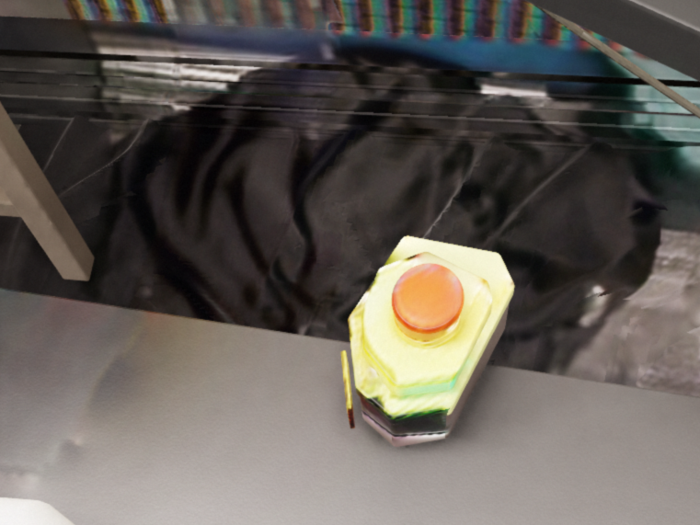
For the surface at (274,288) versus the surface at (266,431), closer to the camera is the surface at (266,431).
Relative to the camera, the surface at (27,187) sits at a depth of 1.5 metres.
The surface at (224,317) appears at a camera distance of 1.7 metres.
